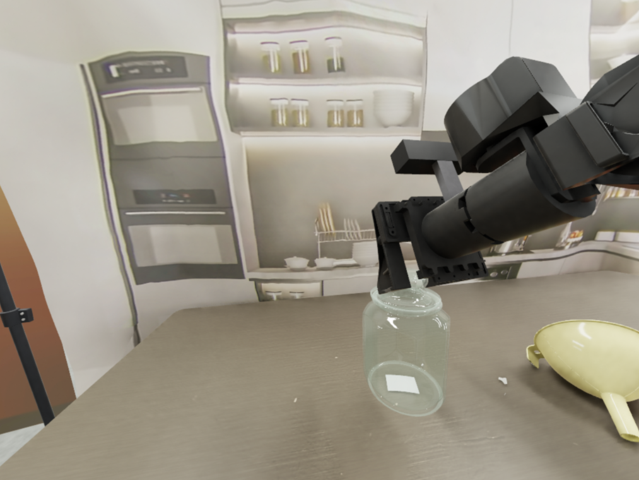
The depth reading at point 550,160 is 5 inches.
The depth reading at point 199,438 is 10 inches.
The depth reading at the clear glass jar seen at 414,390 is 10 inches.
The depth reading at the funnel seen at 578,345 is 11 inches.
